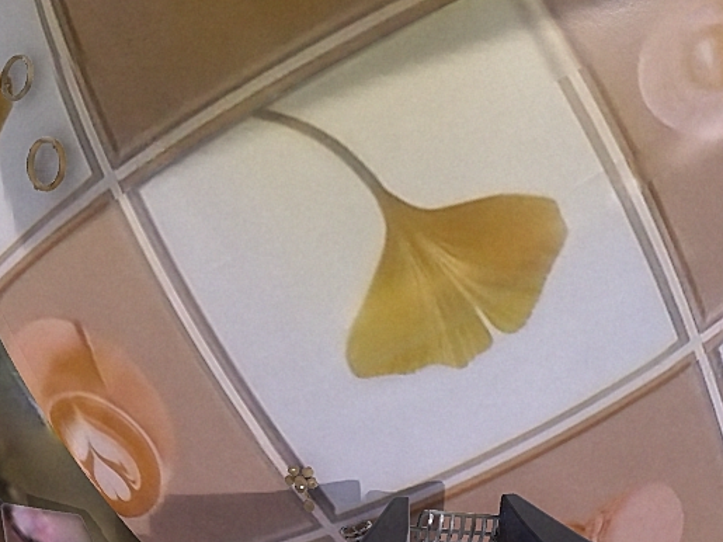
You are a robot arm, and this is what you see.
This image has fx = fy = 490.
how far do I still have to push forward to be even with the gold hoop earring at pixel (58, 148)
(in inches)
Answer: ~0.9 inches.
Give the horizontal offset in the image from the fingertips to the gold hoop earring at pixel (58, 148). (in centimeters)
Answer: Left: 9.5 centimeters.
